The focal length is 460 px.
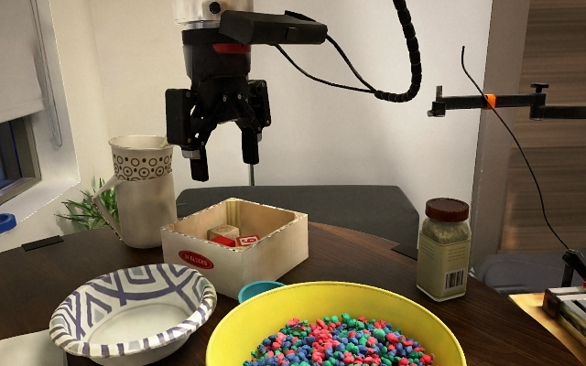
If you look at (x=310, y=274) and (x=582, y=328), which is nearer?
(x=310, y=274)

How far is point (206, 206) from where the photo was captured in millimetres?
1694

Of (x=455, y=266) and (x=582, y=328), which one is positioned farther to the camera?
(x=582, y=328)

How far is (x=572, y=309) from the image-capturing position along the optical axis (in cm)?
68.6

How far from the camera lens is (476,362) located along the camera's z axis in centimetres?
40.7

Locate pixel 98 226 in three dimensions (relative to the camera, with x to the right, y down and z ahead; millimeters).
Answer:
(-543, 121, 1277)

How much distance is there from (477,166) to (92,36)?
5.329 feet

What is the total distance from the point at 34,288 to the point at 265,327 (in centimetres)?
33.1

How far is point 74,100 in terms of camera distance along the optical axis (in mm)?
1597

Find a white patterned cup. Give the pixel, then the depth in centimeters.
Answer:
(150, 161), 60.5 centimeters

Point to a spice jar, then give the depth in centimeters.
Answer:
[451, 259], 48.6 centimeters

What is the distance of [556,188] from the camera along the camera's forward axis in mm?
1949

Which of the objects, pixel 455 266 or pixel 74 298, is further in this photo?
pixel 455 266

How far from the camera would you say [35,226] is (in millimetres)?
1341

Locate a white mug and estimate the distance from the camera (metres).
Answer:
[135, 197], 0.613 metres

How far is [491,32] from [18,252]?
1.727 m

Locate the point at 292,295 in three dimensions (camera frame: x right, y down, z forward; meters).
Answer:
(0.000, 0.097, 0.395)

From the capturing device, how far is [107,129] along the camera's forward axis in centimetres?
187.0

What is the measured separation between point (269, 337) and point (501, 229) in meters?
1.884

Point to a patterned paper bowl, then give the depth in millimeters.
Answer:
(108, 330), 461 millimeters

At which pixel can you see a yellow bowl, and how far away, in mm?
(367, 301), 391 mm

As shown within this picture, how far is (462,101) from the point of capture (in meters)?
0.944
